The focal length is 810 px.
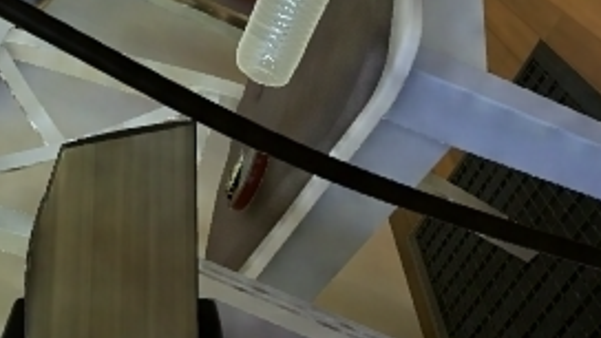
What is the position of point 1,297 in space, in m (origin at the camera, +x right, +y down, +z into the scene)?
(-0.391, 0.169, 1.010)

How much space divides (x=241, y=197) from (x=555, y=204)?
0.68 meters

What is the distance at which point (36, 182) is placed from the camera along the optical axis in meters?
1.29

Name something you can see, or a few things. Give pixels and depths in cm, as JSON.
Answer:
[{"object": "white chair", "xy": [469, 113], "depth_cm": 65.1}]

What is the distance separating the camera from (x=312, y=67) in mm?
776

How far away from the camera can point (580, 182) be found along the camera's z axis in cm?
68.6

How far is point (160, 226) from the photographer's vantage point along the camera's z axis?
136 mm

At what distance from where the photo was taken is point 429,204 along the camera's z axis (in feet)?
0.87

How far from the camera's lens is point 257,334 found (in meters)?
0.58

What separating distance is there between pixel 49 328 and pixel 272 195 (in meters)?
0.61

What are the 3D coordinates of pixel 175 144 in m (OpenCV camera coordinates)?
(-0.022, -0.004, 0.142)

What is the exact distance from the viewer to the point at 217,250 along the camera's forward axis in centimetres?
86.9

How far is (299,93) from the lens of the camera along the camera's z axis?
78.0cm
